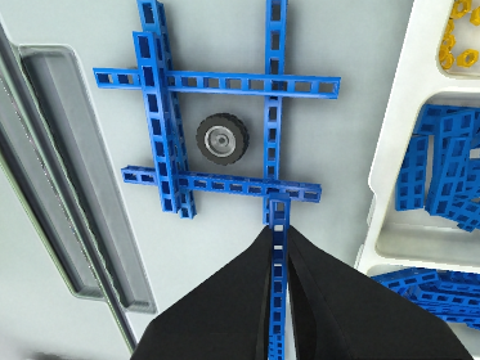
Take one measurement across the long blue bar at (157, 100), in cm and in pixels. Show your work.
Actual size ≈ 9.6 cm
Opposite edges: (146, 32), (176, 213)
Size in pixels = √((176 - 146)² + (213 - 32)²) = 183 px
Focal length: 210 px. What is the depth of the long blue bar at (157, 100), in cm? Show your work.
Depth = focal length × actual size / size in pixels = 210 × 9.6 / 183 = 11.0 cm
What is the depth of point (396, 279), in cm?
15.4
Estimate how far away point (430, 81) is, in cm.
8.6
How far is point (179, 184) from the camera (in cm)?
13.3
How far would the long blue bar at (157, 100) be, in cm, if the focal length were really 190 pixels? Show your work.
Depth = focal length × actual size / size in pixels = 190 × 9.6 / 183 = 10.0 cm
